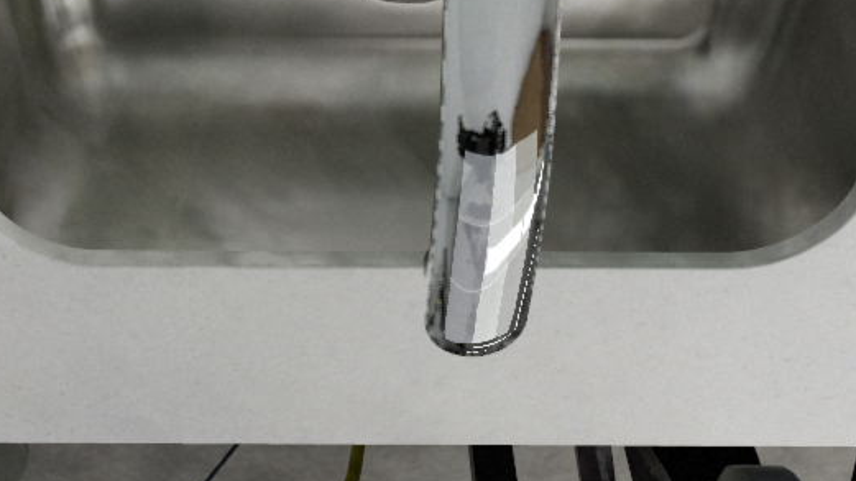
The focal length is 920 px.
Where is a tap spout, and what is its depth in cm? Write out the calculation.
Position in the image: (506, 199)
Edges: (442, 23), (560, 30)
Size in pixels = √((560 − 442)² + (30 − 23)²) = 118 px
Physical size ≈ 2.4 cm
Distance = focal length × physical size ÷ size in pixels = 920 × 2.4 ÷ 118 = 18.7 cm
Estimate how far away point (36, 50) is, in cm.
48.7
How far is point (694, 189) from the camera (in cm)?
46.8
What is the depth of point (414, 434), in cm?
51.8
